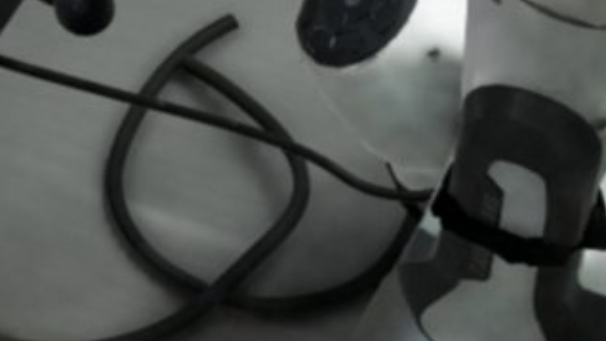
**Question:** Give me the range from the camera to the surface at x=574, y=31.
1: 1.18 m
2: 2.08 m
**Answer:** 2: 2.08 m

**Question:** Quick one: depth of the surface at x=48, y=208?
1: 1.41 m
2: 2.57 m
**Answer:** 2: 2.57 m

**Question:** What's the range from the camera to the surface at x=347, y=242?
1: 4.21 m
2: 11.44 m
3: 6.94 m
4: 2.56 m
**Answer:** 4: 2.56 m

**Question:** Straight-line distance, the surface at x=48, y=208 to the surface at x=574, y=31?
1: 2.28 m
2: 1.12 m
3: 0.55 m
4: 4.63 m
**Answer:** 3: 0.55 m

**Question:** camera to the surface at x=16, y=237 distance pls
1: 8.67 m
2: 3.85 m
3: 2.56 m
4: 5.78 m
**Answer:** 3: 2.56 m

**Question:** How far is the surface at x=469, y=4 from where the picture was taken?
1: 2.13 m
2: 1.52 m
3: 2.99 m
**Answer:** 1: 2.13 m

**Question:** Which object lies further away from the lens, the surface at x=601, y=29 or the surface at x=216, y=35?
1: the surface at x=216, y=35
2: the surface at x=601, y=29
**Answer:** 1: the surface at x=216, y=35

